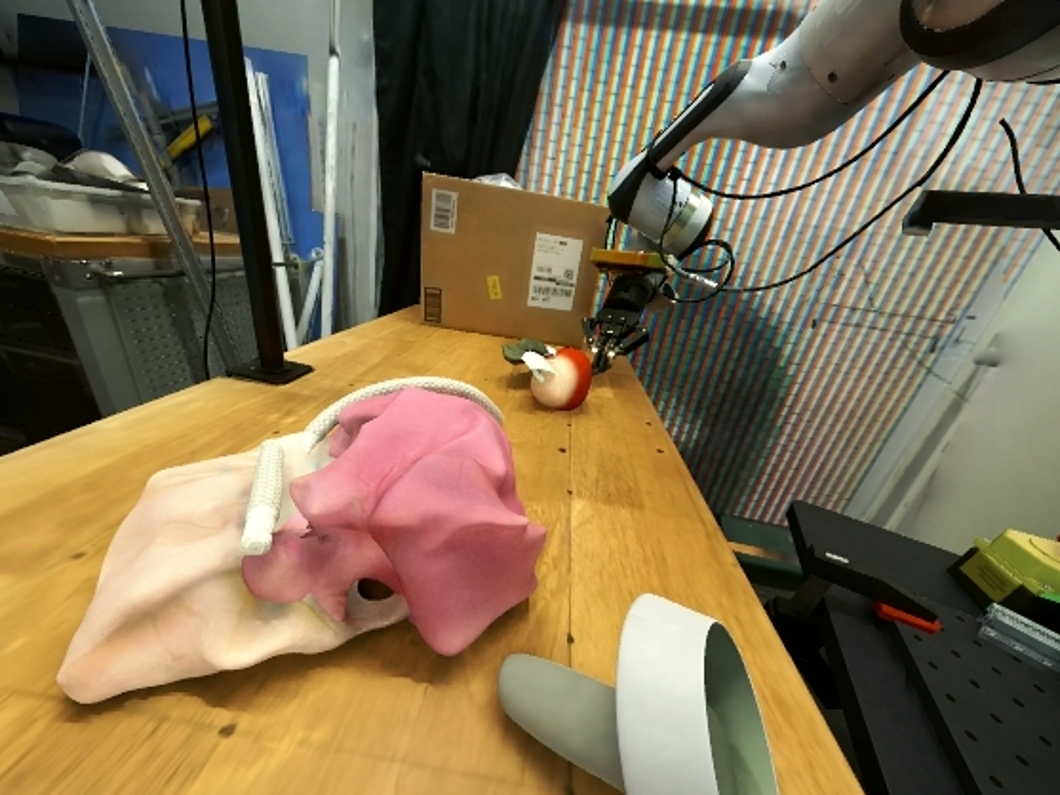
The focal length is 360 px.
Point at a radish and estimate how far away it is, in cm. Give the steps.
Location: (566, 385)
Opposite edges: (537, 403), (551, 348)
Apparent span = sqrt((551 - 537)**2 + (403 - 348)**2) = 57 px
True span ~ 8.2 cm
Distance from the camera = focal length * true span / apparent span = 360 * 8.2 / 57 = 51.8 cm
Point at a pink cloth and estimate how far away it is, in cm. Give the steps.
Location: (444, 525)
Opposite edges: (295, 478), (540, 553)
Apparent span = sqrt((540 - 295)**2 + (553 - 478)**2) = 256 px
True span ~ 13.0 cm
Distance from the camera = focal length * true span / apparent span = 360 * 13.0 / 256 = 18.3 cm
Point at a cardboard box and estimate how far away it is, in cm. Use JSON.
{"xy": [509, 250], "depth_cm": 77.0}
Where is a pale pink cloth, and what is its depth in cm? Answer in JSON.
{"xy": [166, 556], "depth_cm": 17.4}
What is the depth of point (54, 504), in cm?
24.7
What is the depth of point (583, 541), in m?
0.294
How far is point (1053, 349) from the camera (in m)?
1.169
